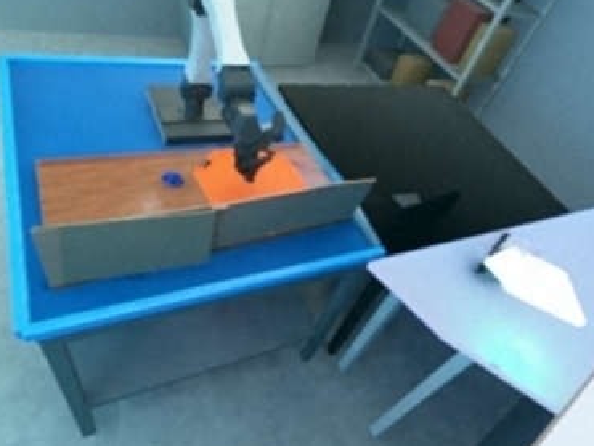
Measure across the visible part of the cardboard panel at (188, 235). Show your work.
Physical size ≈ 75.0 cm
Opposite edges: (40, 257), (356, 211)
Size in pixels = √((356 - 40)² + (257 - 211)²) = 319 px
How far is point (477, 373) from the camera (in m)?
1.889
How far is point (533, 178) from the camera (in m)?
1.709
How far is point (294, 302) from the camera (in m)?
1.600
